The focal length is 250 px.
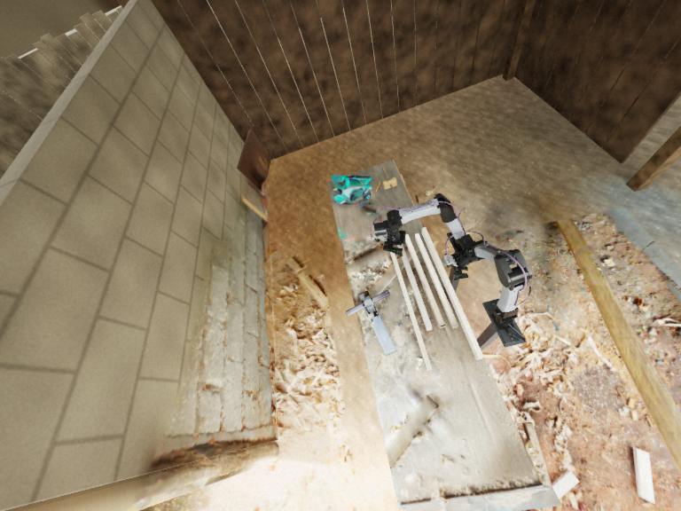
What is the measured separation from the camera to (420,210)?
46.17 inches

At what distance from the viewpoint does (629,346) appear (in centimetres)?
140.8

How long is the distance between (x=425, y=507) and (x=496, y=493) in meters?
0.275

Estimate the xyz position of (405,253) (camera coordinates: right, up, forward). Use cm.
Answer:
(38.8, 1.3, 150.5)

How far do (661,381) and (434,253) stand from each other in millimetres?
1267

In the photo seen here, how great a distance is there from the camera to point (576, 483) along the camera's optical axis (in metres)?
1.469

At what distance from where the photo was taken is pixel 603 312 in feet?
5.169

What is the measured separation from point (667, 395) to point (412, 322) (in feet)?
4.158

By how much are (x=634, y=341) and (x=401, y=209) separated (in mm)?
1539

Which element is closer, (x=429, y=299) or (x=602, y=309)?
(x=429, y=299)

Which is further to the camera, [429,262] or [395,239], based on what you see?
[429,262]

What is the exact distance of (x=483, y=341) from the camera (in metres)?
1.551

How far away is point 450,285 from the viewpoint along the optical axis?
1337mm

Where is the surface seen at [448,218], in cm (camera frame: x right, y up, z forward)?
(50.8, 17.4, 119.2)

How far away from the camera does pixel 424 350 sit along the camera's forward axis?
121.8 centimetres

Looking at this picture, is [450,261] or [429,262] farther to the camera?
[429,262]

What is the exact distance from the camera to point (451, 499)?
982mm
